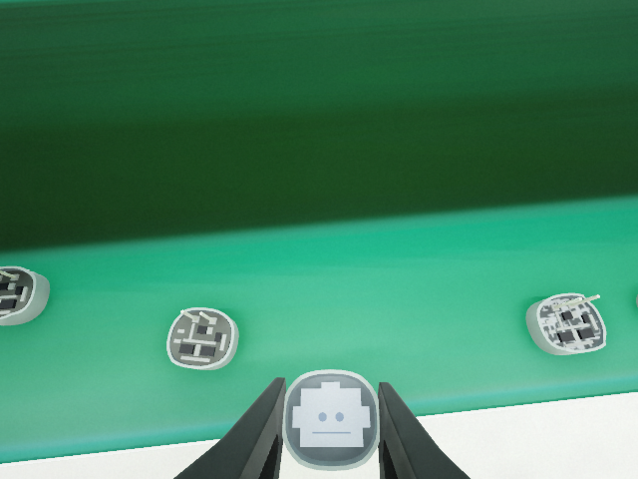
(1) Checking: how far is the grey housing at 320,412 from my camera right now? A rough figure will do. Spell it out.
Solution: Ten centimetres.
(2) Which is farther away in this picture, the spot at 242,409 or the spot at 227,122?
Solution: The spot at 227,122.
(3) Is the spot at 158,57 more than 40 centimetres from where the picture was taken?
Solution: No.
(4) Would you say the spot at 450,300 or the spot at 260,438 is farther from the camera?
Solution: The spot at 450,300.
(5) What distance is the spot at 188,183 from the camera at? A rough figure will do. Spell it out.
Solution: Nineteen centimetres.
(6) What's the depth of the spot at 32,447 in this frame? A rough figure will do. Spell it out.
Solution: Fourteen centimetres.
